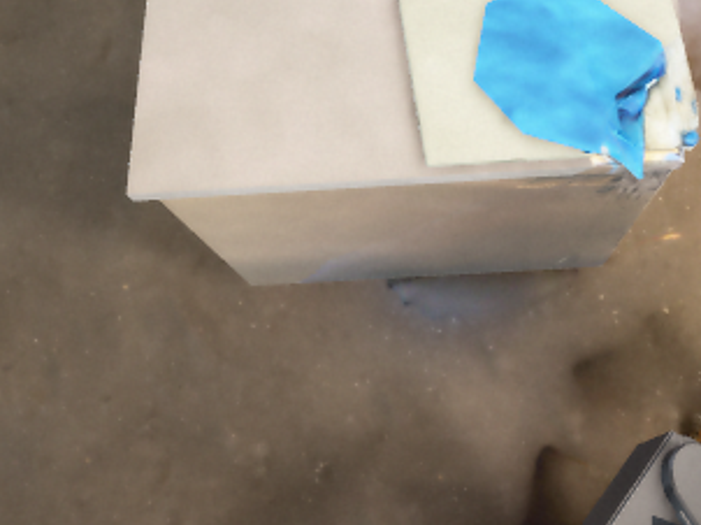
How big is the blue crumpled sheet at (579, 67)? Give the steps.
Actual size ≈ 19.5 cm
Edge pixels: (481, 30), (647, 94)
Apparent size = √((647 − 481)² + (94 − 30)²) = 178 px
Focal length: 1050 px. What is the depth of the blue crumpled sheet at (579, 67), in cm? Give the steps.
Depth = focal length × actual size / apparent size = 1050 × 19.5 / 178 = 115.0 cm
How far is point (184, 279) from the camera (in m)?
1.76
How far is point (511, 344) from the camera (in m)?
1.72
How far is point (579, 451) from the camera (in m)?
1.68
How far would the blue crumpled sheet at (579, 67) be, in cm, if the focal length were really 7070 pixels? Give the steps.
Depth = focal length × actual size / apparent size = 7070 × 19.5 / 178 = 774.5 cm
